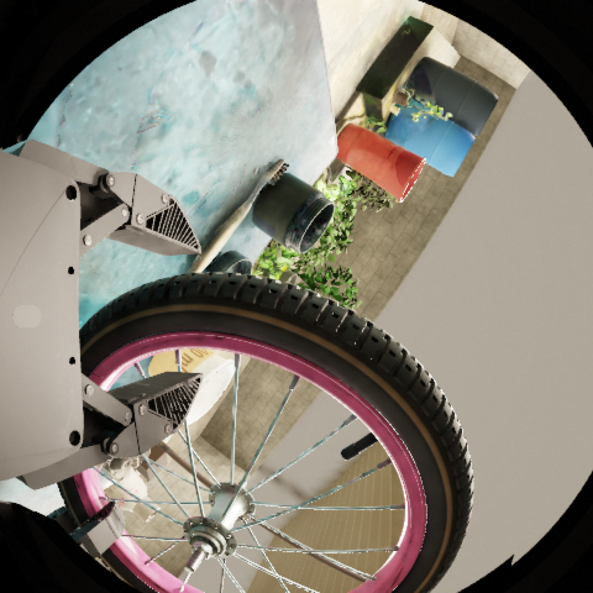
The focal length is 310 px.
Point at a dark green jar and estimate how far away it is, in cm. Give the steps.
Pixel: (298, 220)
Edge pixels: (274, 239), (310, 185)
Apparent span = √((310 − 274)² + (239 − 185)²) = 65 px
Physical span ≈ 8.4 cm
Distance from the camera = focal length × physical span ÷ apparent span = 310 × 8.4 ÷ 65 = 40.1 cm
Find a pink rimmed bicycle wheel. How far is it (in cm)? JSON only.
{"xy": [178, 304], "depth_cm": 19.3}
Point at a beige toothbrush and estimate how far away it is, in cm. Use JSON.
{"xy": [216, 242], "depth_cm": 34.2}
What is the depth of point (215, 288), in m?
0.191
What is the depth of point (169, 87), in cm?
16.8
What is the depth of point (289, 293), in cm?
18.9
